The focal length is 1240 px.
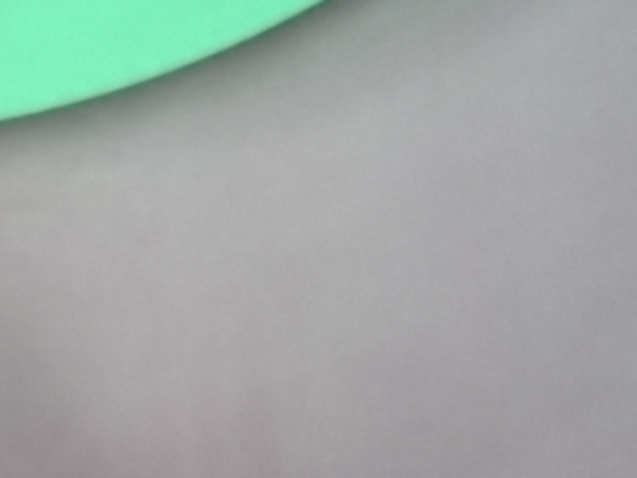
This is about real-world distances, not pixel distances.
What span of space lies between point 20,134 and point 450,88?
48 mm

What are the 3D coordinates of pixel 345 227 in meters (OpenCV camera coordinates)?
(0.003, -0.001, 0.140)

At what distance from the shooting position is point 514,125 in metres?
0.134

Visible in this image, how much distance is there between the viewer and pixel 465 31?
13.1 centimetres

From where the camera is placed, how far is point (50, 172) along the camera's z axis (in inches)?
5.54

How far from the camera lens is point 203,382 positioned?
0.148 m

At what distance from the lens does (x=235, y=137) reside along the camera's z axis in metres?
0.137

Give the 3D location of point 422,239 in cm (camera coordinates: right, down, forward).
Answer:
(1.1, 0.0, 13.9)

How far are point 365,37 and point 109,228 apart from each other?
0.120 feet

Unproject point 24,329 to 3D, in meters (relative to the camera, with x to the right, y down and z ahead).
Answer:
(-0.036, 0.011, 0.148)

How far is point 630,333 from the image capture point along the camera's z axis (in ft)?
0.461

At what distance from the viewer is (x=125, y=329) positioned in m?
0.147

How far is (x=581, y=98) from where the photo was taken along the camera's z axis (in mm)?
132

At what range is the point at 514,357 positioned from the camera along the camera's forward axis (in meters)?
0.143
